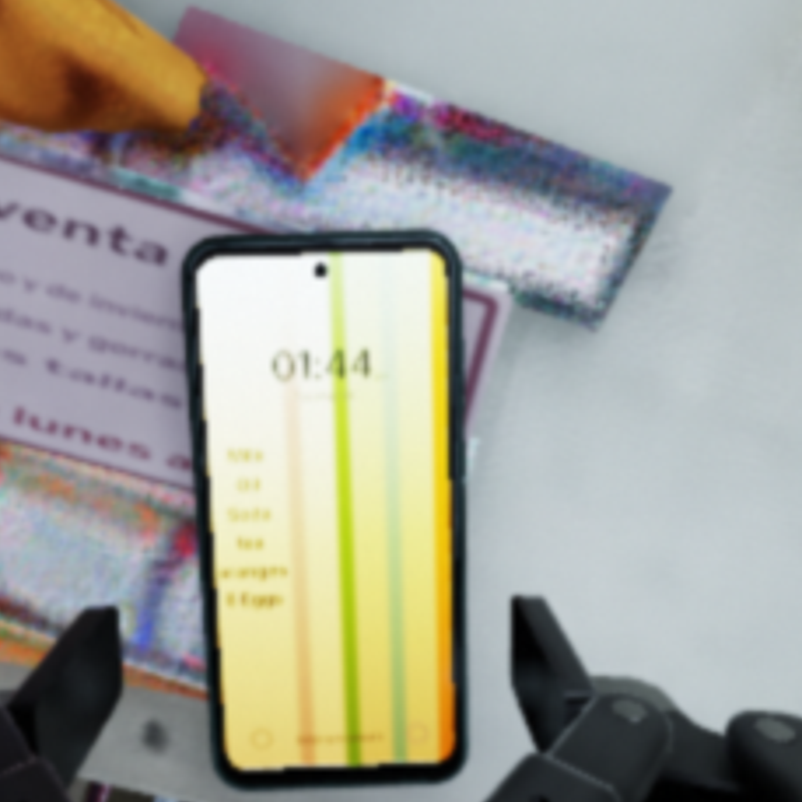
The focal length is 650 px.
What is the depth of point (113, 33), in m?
0.175
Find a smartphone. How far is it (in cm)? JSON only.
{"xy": [376, 611], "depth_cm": 19.7}
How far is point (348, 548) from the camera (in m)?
0.194
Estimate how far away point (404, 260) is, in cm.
18.4
